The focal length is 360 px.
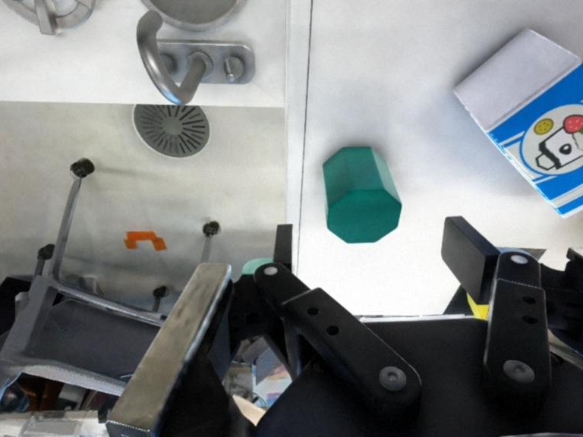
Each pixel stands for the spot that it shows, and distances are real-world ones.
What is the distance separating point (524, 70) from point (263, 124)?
987 millimetres

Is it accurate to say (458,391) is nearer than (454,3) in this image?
Yes

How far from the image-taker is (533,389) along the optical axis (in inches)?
2.75

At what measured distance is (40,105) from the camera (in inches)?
41.12

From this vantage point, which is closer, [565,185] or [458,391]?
[458,391]

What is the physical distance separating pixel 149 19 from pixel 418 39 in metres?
0.33

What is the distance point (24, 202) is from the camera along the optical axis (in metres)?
1.28

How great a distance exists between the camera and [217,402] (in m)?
0.08

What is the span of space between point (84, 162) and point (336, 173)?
116.7 cm

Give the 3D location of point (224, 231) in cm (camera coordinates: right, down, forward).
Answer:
(-25.8, 4.8, 139.2)

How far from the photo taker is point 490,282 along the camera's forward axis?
13.2 cm

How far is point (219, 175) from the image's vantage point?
1217 mm

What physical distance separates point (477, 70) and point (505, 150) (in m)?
0.04

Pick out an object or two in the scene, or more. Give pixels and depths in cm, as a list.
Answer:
- green block [358, 177]: 17.8 cm

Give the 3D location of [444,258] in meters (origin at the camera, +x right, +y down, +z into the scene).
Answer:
(0.070, 0.018, 0.165)

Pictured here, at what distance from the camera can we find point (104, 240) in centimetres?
141.7

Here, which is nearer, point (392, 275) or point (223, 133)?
point (392, 275)

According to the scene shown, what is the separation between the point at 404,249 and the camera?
26.0cm
